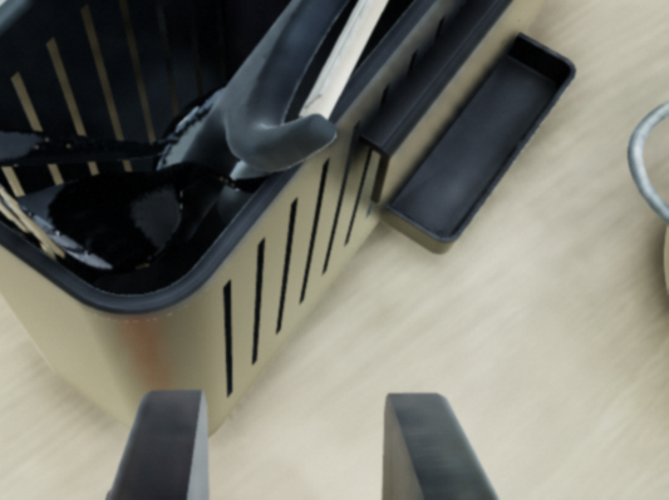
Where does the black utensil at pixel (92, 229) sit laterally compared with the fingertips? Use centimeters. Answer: From here, 3 centimeters left.
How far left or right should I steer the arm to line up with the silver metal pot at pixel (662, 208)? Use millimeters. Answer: Roughly 93 millimeters right.
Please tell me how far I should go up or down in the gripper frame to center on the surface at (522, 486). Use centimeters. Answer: Move 6 centimeters down.
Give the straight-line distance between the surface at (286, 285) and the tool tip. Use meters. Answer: roughly 0.11 meters
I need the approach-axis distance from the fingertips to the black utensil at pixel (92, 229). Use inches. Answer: It's 3 inches.
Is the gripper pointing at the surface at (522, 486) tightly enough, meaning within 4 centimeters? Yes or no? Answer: no
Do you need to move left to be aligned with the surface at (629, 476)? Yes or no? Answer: no
